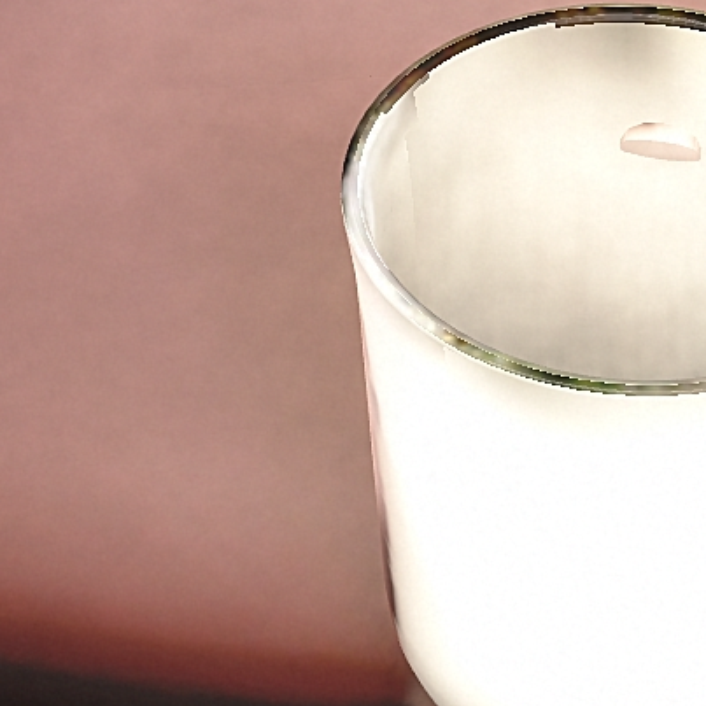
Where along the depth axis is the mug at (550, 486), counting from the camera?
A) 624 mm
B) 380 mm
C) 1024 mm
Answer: A) 624 mm
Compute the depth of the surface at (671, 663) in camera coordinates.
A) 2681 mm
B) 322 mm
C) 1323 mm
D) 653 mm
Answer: D) 653 mm
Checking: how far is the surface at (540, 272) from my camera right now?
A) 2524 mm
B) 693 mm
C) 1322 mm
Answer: B) 693 mm
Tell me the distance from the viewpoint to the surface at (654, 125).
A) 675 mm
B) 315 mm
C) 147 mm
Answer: A) 675 mm
